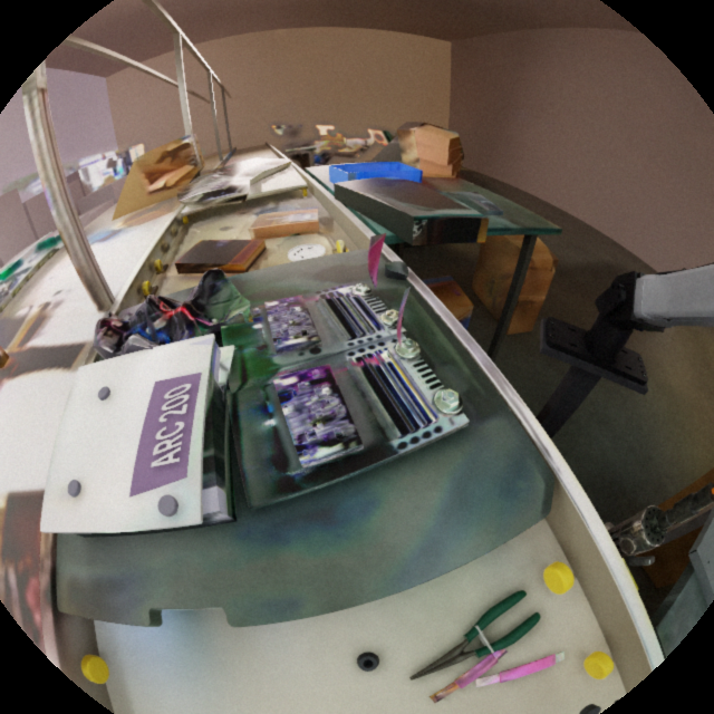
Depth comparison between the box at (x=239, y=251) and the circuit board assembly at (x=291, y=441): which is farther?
The box.
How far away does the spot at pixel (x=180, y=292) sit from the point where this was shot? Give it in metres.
Approximately 0.52 m.
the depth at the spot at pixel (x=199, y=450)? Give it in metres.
Approximately 0.23 m.
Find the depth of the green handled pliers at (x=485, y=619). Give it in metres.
Approximately 0.19 m.
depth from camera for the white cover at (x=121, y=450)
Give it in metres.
Approximately 0.23 m.
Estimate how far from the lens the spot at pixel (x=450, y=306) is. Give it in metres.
Approximately 1.21 m.
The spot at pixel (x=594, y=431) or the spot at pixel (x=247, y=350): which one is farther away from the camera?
The spot at pixel (x=594, y=431).
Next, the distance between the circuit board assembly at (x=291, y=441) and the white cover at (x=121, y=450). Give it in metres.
Approximately 0.18 m.
